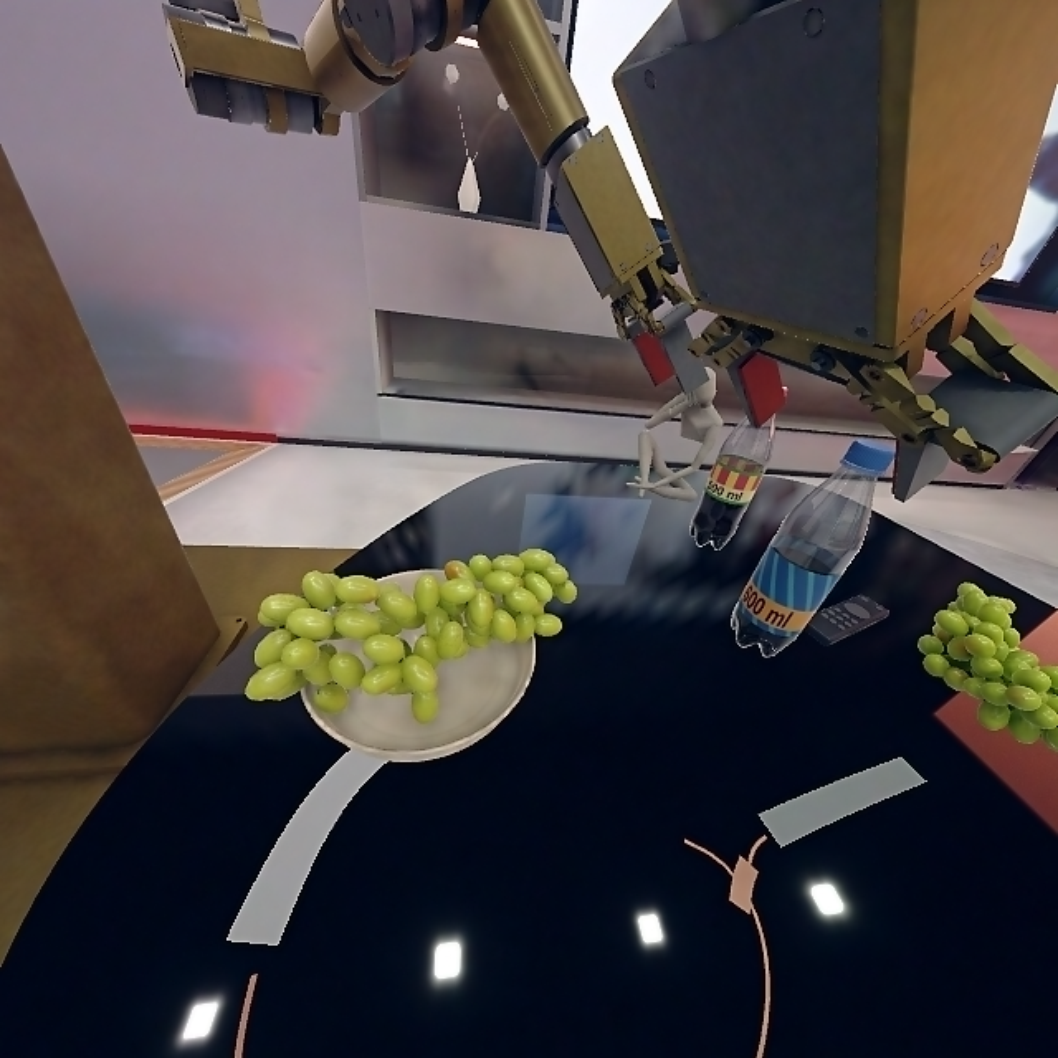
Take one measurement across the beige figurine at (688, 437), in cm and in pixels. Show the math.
Actual span ≈ 13.1 cm
Edge pixels: (646, 422), (712, 446)
Apparent span = √((712 - 646)² + (446 - 422)²) = 70 px
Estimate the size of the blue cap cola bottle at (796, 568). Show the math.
Actual span ≈ 20.7 cm
Edge pixels: (742, 646), (868, 469)
Apparent span = √((868 - 742)² + (646 - 469)²) = 217 px
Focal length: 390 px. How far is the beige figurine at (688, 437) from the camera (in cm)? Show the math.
Distance = focal length · actual span / apparent span = 390 · 13.1 / 70 = 73.0 cm
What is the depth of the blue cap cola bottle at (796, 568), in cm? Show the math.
Distance = focal length · actual span / apparent span = 390 · 20.7 / 217 = 37.2 cm
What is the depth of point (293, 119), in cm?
44.5
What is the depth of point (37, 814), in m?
0.312
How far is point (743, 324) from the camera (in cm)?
18.5
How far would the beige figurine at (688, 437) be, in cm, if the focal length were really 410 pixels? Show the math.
Distance = focal length · actual span / apparent span = 410 · 13.1 / 70 = 76.7 cm
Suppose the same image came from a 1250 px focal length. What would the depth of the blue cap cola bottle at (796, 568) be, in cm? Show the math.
Distance = focal length · actual span / apparent span = 1250 · 20.7 / 217 = 119.2 cm
